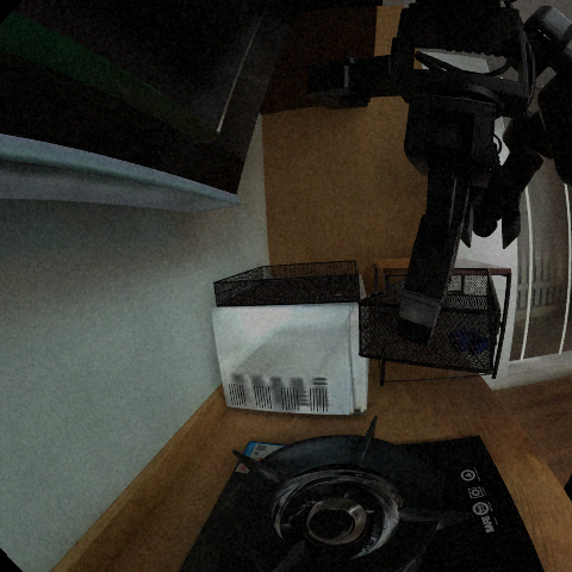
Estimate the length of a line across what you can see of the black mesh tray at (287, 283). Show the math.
Physical span ~ 26.7 cm
Edge pixels: (214, 288), (358, 280)
Span in pixels = sqrt((358 - 214)**2 + (288 - 280)**2) = 144 px
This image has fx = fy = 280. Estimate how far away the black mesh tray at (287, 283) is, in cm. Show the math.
Distance = focal length * physical span / span in pixels = 280 * 26.7 / 144 = 51.9 cm
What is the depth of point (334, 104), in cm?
21.4
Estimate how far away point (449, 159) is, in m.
0.137
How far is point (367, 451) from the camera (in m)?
0.339
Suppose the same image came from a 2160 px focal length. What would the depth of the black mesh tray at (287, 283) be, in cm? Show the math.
Distance = focal length * physical span / span in pixels = 2160 * 26.7 / 144 = 400.5 cm
